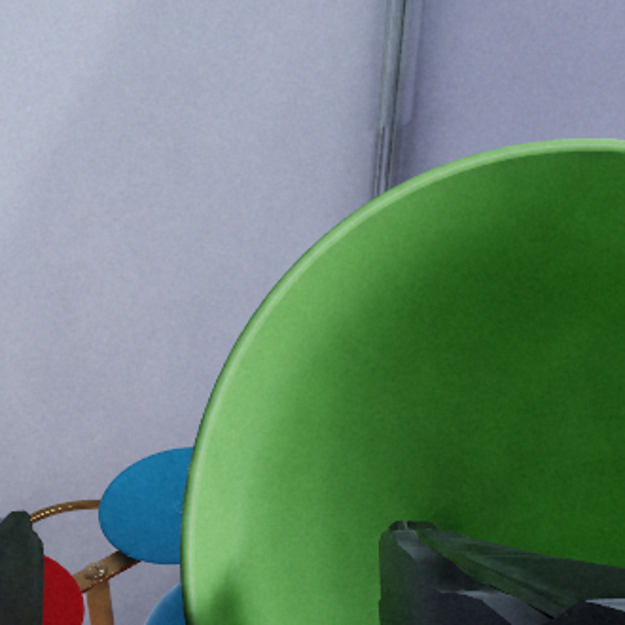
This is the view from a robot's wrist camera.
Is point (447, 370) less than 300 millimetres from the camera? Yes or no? Yes.
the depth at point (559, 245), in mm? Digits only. 120
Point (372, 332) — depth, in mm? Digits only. 142
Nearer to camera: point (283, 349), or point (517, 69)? point (283, 349)
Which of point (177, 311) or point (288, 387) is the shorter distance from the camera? point (288, 387)
